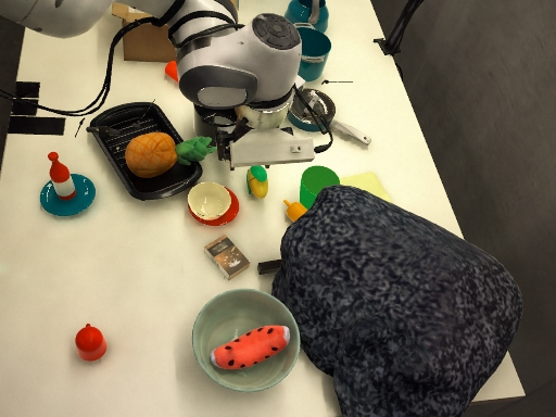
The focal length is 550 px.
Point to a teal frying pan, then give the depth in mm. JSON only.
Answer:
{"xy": [356, 136], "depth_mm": 1235}

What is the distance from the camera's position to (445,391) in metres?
0.850

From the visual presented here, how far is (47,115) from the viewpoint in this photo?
1.142 m

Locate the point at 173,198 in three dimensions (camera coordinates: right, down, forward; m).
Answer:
(-0.205, -0.020, 1.077)

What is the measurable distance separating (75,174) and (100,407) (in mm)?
447

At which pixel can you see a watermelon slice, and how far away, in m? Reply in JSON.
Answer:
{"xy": [254, 344], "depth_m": 0.866}

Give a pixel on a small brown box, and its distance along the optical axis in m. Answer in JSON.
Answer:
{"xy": [229, 254], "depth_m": 1.003}

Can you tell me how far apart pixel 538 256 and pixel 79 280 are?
3.302 ft

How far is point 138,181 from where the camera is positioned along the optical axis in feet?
3.548

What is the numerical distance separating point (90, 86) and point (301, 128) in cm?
47.5

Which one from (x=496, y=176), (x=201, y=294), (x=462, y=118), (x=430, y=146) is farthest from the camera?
(x=430, y=146)

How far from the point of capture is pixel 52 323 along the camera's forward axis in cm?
89.4

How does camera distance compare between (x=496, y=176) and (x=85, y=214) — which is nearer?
(x=85, y=214)

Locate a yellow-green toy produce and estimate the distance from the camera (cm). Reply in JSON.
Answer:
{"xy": [261, 189], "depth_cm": 108.4}

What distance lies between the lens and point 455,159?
1633 mm

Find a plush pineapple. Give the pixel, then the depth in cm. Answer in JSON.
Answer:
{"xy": [151, 162], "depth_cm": 104.6}

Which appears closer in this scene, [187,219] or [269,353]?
[269,353]

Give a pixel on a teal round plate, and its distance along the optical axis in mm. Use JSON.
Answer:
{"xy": [51, 206], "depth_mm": 1012}

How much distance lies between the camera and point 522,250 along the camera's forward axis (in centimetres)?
133.4

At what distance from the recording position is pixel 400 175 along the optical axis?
1.219m

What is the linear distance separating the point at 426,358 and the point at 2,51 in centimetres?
218.8

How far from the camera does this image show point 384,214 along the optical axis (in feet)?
3.025

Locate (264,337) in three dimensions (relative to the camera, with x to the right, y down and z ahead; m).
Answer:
(-0.021, 0.203, 0.867)
